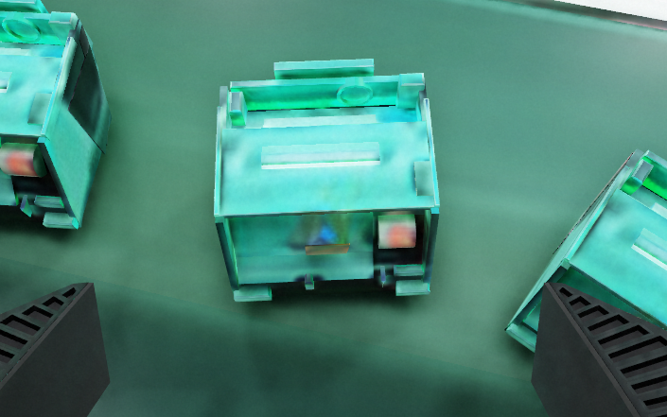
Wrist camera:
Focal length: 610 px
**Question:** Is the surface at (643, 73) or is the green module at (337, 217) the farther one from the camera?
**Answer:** The surface at (643, 73).

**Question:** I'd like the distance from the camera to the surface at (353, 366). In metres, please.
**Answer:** 0.221 m.

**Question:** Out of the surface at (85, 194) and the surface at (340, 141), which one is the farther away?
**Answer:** The surface at (85, 194).

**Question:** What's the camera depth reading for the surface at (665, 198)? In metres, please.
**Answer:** 0.212 m.

